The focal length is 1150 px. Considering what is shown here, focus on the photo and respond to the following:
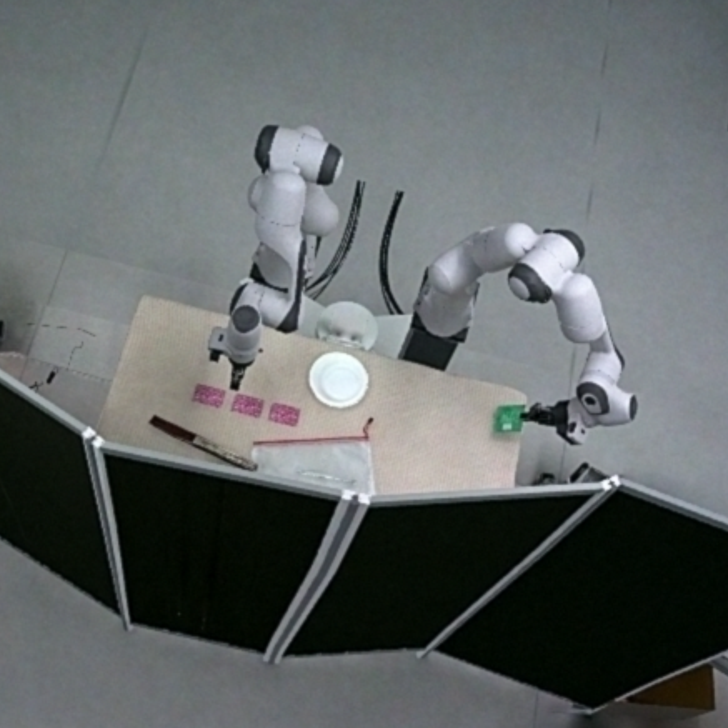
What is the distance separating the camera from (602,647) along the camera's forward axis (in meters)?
3.14

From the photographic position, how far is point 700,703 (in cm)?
358.4

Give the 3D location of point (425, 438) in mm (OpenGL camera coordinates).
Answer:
(177, -216, -3291)

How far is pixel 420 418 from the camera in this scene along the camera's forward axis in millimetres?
3315

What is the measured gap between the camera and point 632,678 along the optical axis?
10.888 feet

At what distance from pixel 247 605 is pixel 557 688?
3.848 ft

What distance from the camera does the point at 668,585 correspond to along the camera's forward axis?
8.504ft

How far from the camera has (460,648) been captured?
3.59m

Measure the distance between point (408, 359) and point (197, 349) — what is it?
0.69 meters

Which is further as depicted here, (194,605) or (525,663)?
(525,663)

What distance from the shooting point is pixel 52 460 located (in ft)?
7.95

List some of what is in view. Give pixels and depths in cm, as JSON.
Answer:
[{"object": "folding fan", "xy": [252, 467], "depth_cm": 314.9}, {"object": "folding screen", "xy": [498, 592], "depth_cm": 295.3}, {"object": "white plate", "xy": [347, 377], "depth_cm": 333.0}]

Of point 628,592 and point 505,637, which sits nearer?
point 628,592

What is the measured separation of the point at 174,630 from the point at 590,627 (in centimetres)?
131.6

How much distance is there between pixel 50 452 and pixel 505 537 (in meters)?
0.98

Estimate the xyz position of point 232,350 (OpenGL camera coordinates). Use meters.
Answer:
(-0.337, 0.034, -2.940)

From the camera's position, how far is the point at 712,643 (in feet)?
9.31

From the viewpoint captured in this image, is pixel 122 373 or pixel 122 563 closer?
pixel 122 563
